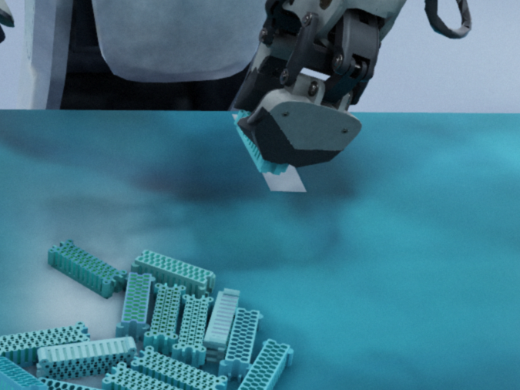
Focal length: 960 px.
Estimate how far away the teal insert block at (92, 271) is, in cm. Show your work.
True size ≈ 5.2 cm
Endpoints: (52, 248), (122, 288)
Size in the image = √((122 − 52)² + (288 − 248)²) = 81 px
Distance = focal length × true size ÷ size in the image = 960 × 5.2 ÷ 81 = 61.6 cm
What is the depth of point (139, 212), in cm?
67.2
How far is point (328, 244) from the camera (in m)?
0.679
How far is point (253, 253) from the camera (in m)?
0.653
